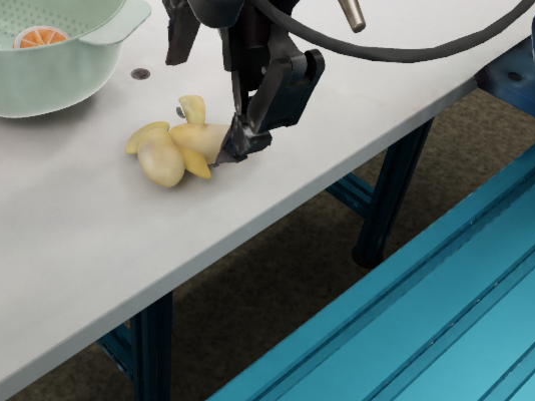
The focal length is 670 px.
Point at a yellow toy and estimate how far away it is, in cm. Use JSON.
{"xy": [179, 142], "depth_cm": 52.5}
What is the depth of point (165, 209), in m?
0.521
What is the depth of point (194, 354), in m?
1.279
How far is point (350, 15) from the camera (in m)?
0.302
